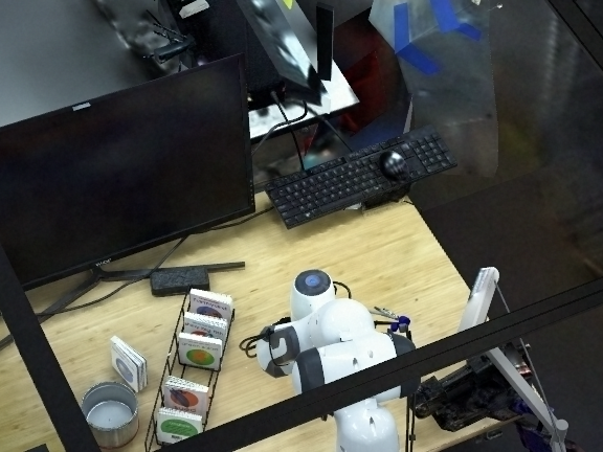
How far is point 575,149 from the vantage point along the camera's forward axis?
529.2cm

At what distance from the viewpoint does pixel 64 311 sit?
12.900 feet

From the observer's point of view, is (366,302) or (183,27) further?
(183,27)

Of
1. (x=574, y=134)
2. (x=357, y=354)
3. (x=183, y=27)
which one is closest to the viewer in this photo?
(x=357, y=354)

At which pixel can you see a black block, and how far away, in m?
[201, 279], 3.981 m

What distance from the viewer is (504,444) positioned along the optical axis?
4.672 metres

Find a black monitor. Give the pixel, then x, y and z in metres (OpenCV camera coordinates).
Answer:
(147,135), at (-0.316, -0.186, 3.789)

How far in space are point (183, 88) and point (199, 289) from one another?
475mm

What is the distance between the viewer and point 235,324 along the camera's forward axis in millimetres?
3949

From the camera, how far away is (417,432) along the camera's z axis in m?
3.801

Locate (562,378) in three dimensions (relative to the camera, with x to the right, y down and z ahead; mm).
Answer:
(681, 397, 4803)

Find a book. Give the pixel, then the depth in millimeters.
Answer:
(126,361), 3786 millimeters

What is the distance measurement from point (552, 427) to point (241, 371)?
2.532ft

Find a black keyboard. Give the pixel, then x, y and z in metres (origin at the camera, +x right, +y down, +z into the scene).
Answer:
(316, 197), at (0.034, -0.064, 4.084)

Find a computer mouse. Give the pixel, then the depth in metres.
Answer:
[386,160], 4.116 metres

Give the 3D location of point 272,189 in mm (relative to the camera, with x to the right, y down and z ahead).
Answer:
(-64, -80, 4091)

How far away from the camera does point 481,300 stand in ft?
11.255

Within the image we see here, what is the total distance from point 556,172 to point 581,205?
0.442 feet

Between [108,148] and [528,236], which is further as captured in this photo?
[528,236]

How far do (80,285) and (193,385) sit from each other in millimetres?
409

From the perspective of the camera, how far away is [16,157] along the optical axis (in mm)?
3676

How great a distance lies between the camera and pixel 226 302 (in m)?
3.859
